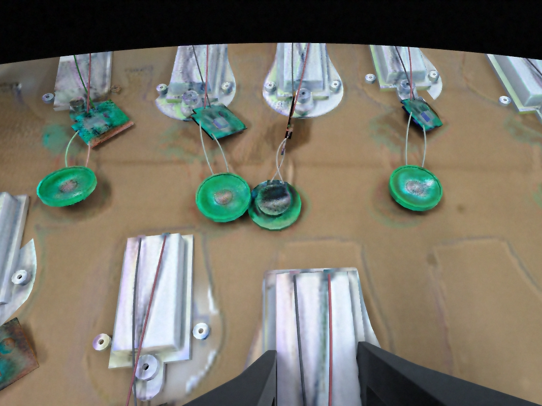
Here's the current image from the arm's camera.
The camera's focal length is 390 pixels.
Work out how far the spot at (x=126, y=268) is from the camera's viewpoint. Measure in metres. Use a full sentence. The camera depth at the spot at (x=126, y=268) is 0.185 metres.
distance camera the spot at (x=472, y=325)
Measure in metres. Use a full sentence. The distance between the camera and the spot at (x=472, y=325) comes out to 0.176 metres.
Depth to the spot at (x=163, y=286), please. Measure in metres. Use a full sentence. From the viewpoint of this photo, the spot at (x=163, y=286) is 0.180 metres away.
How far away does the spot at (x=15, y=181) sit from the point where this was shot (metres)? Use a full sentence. From the look of it, the spot at (x=15, y=181) is 0.232 metres from the camera.
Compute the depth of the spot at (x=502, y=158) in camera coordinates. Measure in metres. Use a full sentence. The distance from the camera to the spot at (x=502, y=158) is 0.228 metres.
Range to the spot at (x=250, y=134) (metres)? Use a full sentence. The camera sees the spot at (x=250, y=134) at a depth of 0.246 metres.
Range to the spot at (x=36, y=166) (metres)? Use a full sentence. The range from the camera to the spot at (x=36, y=166) is 0.238 metres.
